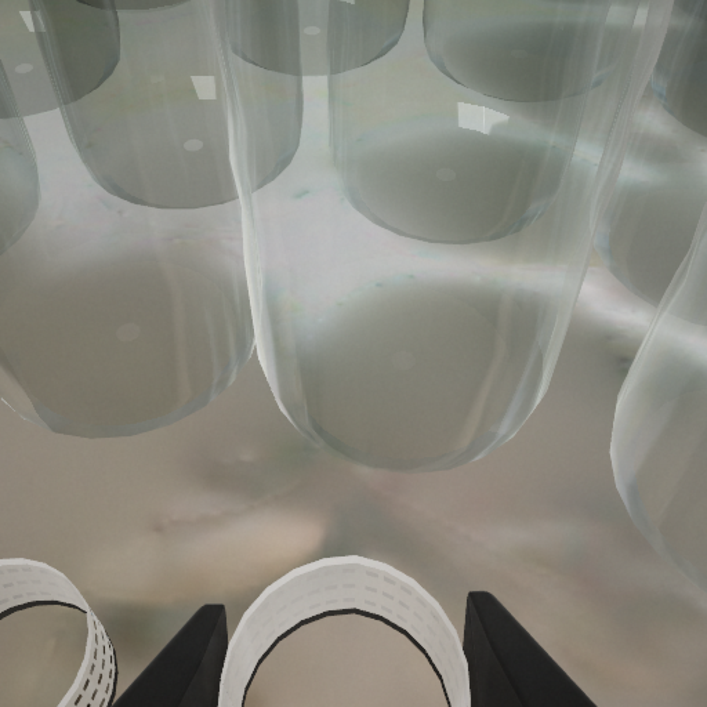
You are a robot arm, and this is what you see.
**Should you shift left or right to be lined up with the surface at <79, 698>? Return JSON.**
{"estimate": "left"}

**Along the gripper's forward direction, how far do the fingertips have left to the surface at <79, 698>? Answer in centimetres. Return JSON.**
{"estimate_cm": 1.1}

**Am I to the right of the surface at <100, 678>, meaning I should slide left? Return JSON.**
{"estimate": true}

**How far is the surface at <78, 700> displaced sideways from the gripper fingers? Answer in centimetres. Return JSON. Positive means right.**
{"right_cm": -4.4}

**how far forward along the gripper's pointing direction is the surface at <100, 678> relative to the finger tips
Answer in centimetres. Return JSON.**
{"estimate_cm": 1.8}

